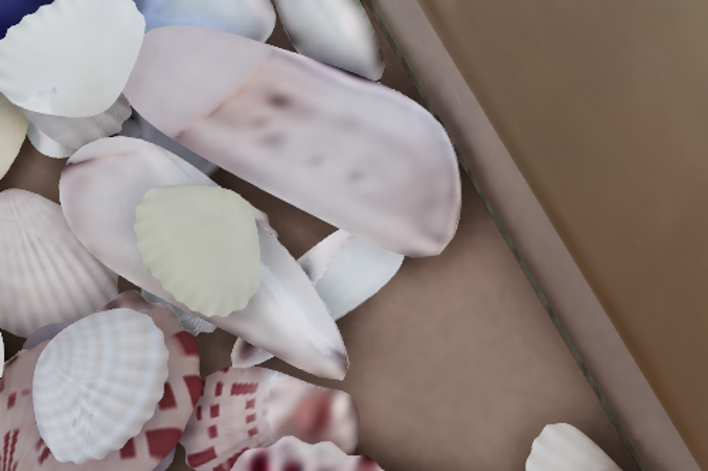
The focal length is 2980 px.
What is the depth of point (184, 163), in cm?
48.2
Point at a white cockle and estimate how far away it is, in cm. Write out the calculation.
Position in the image: (121, 355)
Endpoints: (34, 405), (166, 365)
Apparent size = √((166 − 34)² + (405 − 365)²) = 138 px
Physical size ≈ 2.2 cm
Distance = focal length × physical size / apparent size = 2980 × 2.2 / 138 = 47.5 cm
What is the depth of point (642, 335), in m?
0.438
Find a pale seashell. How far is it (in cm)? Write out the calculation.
Position in the image: (327, 139)
Endpoints: (270, 193), (334, 65)
Apparent size = √((334 − 270)² + (193 − 65)²) = 143 px
Physical size ≈ 2.4 cm
Distance = focal length × physical size / apparent size = 2980 × 2.4 / 143 = 50.0 cm
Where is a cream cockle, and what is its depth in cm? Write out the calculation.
Position in the image: (181, 246)
Endpoints: (197, 185), (197, 310)
Apparent size = 310 − 185 = 125 px
Physical size ≈ 2.1 cm
Distance = focal length × physical size / apparent size = 2980 × 2.1 / 125 = 50.1 cm
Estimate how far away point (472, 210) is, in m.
0.489
